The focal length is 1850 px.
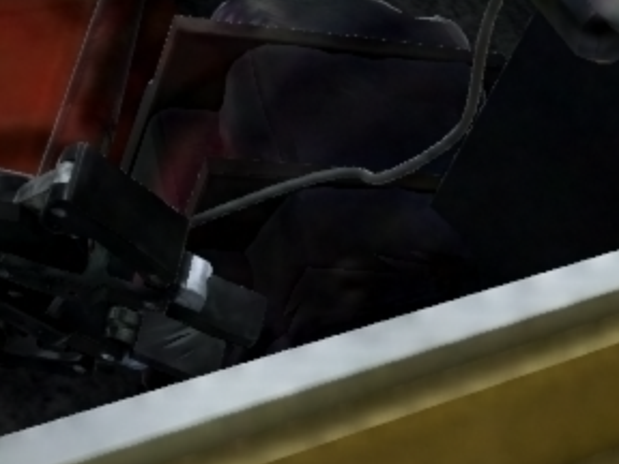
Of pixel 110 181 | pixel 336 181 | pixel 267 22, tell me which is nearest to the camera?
pixel 110 181

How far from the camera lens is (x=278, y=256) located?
153.0cm

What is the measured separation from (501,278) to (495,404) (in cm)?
80.4

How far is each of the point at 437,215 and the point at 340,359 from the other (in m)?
0.889

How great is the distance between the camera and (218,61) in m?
1.652

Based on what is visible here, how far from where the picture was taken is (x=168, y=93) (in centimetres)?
167.1

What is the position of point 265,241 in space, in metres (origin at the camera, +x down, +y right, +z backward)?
(0.008, -0.037, -1.556)

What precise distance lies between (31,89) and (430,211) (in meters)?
0.547

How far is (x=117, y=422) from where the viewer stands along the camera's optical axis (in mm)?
631

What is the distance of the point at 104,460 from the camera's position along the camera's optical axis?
623 mm

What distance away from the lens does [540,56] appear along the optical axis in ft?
4.383

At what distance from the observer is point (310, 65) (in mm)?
1642

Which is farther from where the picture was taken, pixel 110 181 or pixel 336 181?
pixel 336 181

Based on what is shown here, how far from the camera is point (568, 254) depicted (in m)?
1.438

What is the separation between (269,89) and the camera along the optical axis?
1615 mm

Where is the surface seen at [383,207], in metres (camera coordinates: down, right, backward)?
(-0.021, 0.062, -1.553)

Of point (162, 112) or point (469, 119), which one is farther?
point (162, 112)

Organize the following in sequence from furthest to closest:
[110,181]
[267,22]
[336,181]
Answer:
1. [267,22]
2. [336,181]
3. [110,181]

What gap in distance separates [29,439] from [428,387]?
16.6cm

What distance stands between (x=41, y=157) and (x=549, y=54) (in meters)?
0.695

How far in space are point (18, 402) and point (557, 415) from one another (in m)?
0.961

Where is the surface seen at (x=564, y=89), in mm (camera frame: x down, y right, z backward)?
(-104, 185, -1333)

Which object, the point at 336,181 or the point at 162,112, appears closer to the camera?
the point at 336,181
